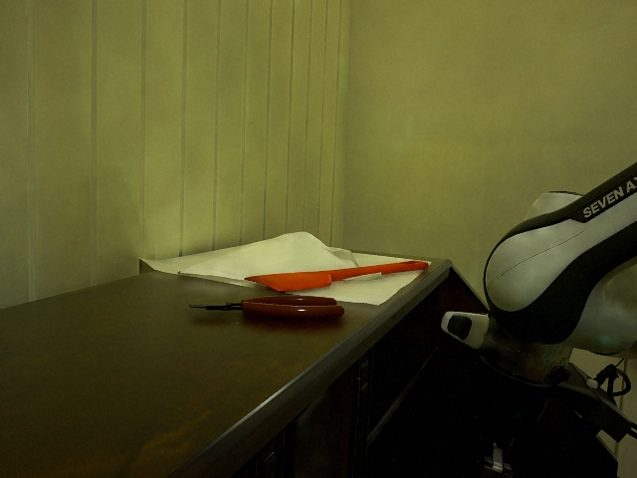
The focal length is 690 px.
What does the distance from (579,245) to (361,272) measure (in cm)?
28.4

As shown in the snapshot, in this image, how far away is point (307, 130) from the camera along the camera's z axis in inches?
48.07

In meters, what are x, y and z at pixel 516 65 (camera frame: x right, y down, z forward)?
(0.371, -0.326, 1.294)

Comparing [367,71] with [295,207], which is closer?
[295,207]

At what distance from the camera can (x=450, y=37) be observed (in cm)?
133.4

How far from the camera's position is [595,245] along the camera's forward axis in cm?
49.2

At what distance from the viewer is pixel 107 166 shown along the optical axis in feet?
2.27

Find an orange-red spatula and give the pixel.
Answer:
(318, 280)

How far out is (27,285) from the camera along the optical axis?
0.60 metres

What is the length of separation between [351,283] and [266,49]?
466mm

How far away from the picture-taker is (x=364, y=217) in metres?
1.45

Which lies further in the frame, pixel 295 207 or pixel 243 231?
pixel 295 207

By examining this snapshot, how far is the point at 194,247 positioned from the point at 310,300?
0.32 m

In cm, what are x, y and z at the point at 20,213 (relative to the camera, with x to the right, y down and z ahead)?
(-25.3, -2.2, 58.4)

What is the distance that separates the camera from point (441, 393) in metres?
0.95

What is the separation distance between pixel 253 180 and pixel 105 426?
0.72 metres

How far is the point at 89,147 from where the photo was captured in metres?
0.66

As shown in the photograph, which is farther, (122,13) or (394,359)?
(394,359)
